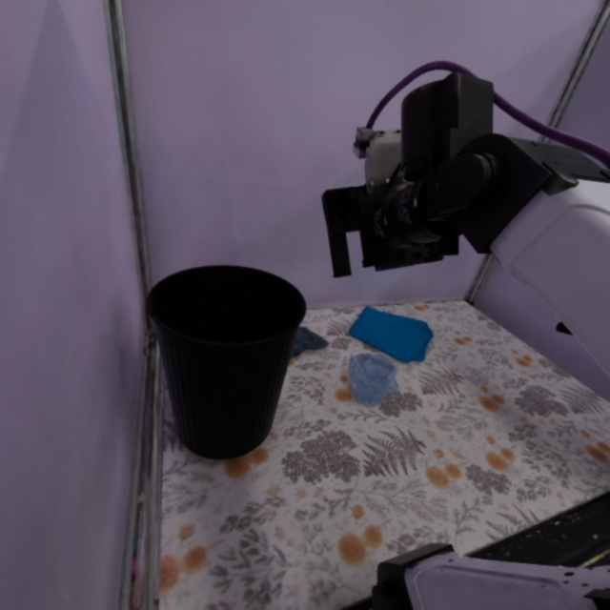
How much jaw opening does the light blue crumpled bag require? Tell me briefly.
That'd be about 10.1 cm.
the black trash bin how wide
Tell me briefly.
Roughly 19.7 cm.
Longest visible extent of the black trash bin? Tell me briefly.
It comes to about 33.4 cm.
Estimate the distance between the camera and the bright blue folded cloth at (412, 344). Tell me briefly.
The depth is 93.0 cm.
